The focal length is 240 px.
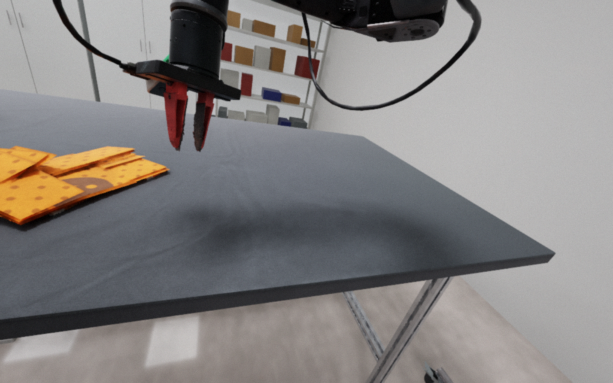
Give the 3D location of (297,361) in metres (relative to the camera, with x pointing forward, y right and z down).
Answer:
(1.074, -0.038, 0.755)

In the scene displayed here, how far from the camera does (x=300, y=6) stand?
1.099 feet

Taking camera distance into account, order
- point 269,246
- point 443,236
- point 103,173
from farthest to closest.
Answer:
point 443,236, point 103,173, point 269,246

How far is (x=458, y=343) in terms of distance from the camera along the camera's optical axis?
132.3cm

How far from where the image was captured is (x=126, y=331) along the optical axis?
104.2 centimetres

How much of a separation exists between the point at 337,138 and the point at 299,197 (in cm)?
65.6

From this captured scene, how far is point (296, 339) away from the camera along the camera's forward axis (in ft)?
3.80

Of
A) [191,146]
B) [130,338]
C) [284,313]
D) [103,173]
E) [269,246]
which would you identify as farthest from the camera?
[284,313]

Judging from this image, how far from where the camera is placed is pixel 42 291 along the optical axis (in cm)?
25.2

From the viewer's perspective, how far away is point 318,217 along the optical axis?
1.596 ft

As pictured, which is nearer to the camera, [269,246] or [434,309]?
[269,246]

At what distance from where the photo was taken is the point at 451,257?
1.501 ft

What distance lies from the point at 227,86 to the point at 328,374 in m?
1.21

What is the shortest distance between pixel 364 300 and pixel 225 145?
4.000 feet

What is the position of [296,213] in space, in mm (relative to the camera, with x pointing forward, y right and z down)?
(484, -20, 44)

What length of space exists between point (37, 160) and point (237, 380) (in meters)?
1.01

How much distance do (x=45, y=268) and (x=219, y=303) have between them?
19.6 cm

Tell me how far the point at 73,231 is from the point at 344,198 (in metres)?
0.48

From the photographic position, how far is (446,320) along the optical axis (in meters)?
1.44

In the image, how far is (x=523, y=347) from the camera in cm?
138.5

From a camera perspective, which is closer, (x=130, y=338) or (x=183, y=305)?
(x=183, y=305)

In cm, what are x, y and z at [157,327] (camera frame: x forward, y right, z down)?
(108.1, -66.3, 60.7)

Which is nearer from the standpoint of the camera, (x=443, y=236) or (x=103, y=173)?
(x=103, y=173)
